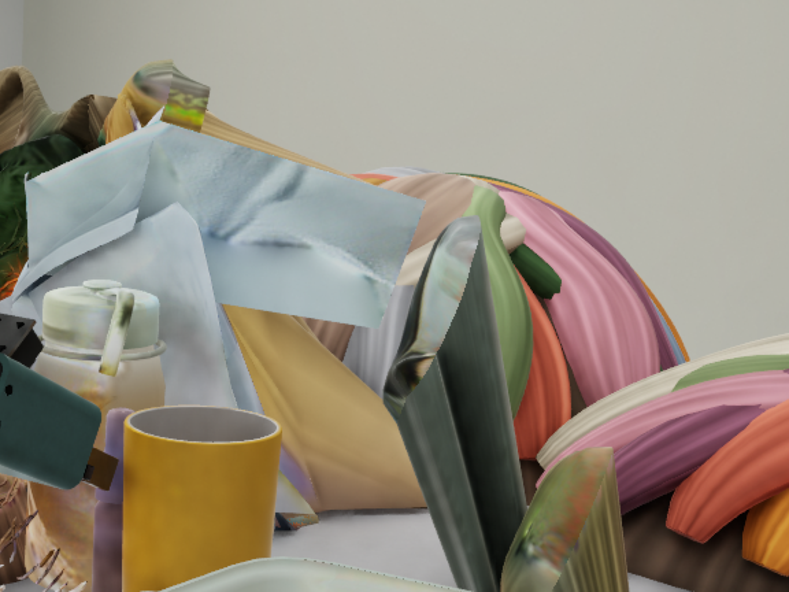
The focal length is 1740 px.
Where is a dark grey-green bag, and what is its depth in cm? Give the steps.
Position in the image: (459, 393)
Edge pixels: (393, 418), (509, 399)
Apparent size = sqrt((509 - 393)^2 + (418 - 399)^2) = 118 px
True size ≈ 6.5 cm
Distance = focal length * true size / apparent size = 1740 * 6.5 / 118 = 95.8 cm
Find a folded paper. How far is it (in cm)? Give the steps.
Position in the image: (347, 255)
Edge pixels: (26, 184), (408, 249)
Apparent size = sqrt((408 - 26)^2 + (249 - 184)^2) = 387 px
True size ≈ 23.9 cm
Distance = focal length * true size / apparent size = 1740 * 23.9 / 387 = 107.5 cm
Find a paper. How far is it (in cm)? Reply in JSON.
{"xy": [80, 237], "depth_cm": 104.6}
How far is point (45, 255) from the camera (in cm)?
105.9
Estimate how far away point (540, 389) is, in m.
1.235
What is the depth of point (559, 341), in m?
1.297
